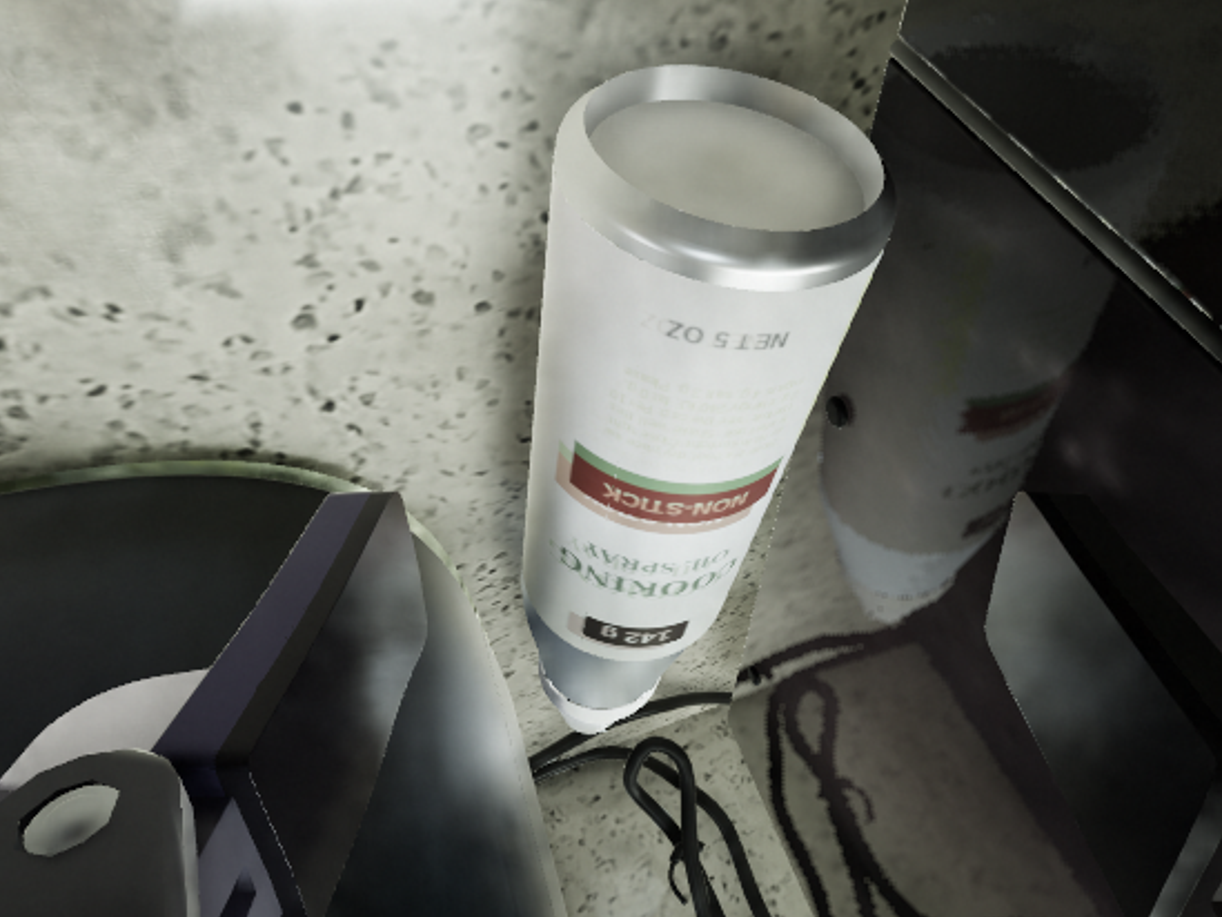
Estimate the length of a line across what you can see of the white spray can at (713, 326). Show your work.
Real span ≈ 12.1 cm
Endpoints: (689, 645), (733, 71)
Apparent span = √((733 − 689)² + (645 − 71)²) = 576 px
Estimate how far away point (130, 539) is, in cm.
14.7
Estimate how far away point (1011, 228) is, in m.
0.107
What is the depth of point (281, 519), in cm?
16.4
